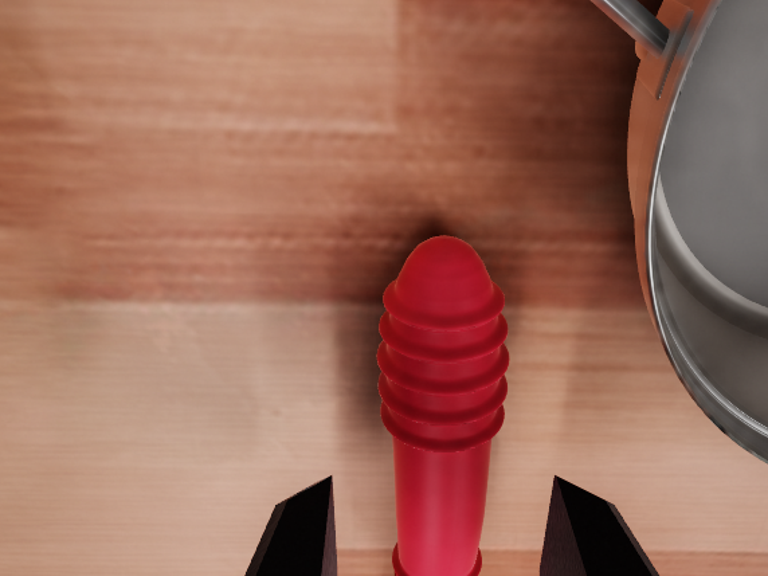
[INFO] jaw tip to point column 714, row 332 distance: 5.7 cm.
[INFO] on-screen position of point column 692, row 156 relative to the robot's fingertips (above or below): Above.
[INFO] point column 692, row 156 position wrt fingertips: Right 3.9 cm, then up 6.0 cm, then forward 2.1 cm.
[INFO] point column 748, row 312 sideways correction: Right 5.5 cm.
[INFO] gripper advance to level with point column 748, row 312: 2.0 cm.
